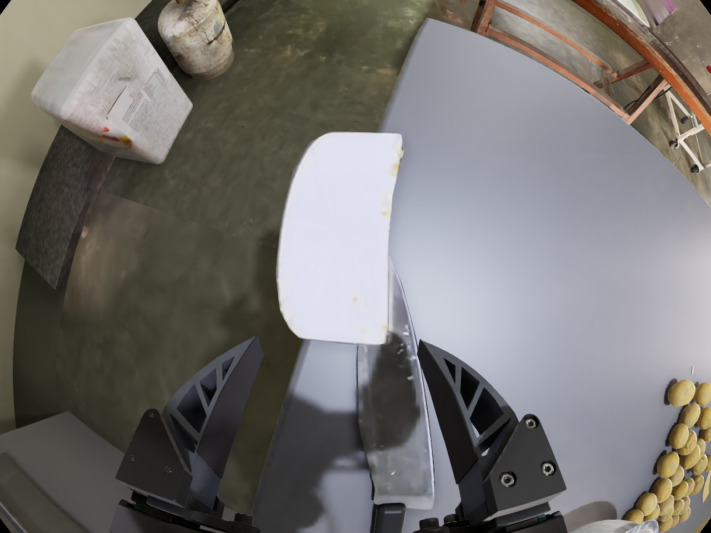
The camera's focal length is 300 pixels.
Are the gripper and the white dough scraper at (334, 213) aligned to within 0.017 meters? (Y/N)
N

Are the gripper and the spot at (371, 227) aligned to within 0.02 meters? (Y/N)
N

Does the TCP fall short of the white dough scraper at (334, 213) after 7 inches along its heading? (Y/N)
N

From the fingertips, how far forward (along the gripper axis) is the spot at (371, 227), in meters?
About 0.071 meters along the axis.

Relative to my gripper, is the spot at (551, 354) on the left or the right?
From what I can see, right.

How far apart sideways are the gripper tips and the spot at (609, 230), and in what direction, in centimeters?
About 23.9 centimeters right, I think.

